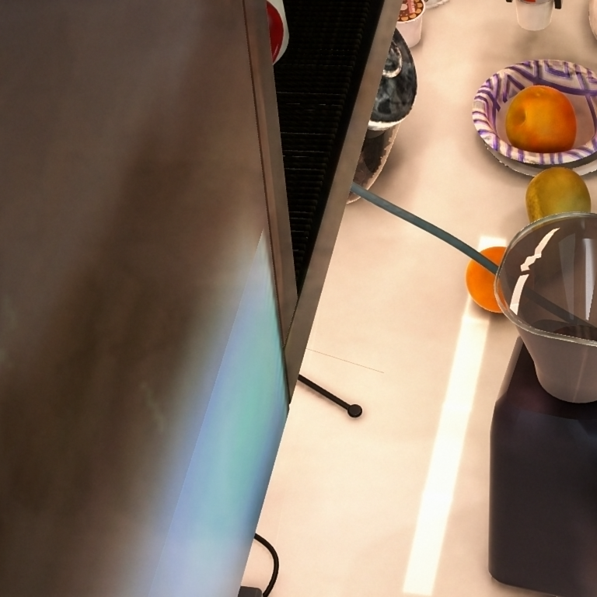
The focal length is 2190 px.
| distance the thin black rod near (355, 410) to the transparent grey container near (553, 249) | 1.3 feet |
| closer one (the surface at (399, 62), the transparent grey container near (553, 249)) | the transparent grey container near (553, 249) |
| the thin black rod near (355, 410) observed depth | 6.7 feet |
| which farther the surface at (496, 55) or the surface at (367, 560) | the surface at (496, 55) |
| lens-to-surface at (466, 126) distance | 7.5 feet |
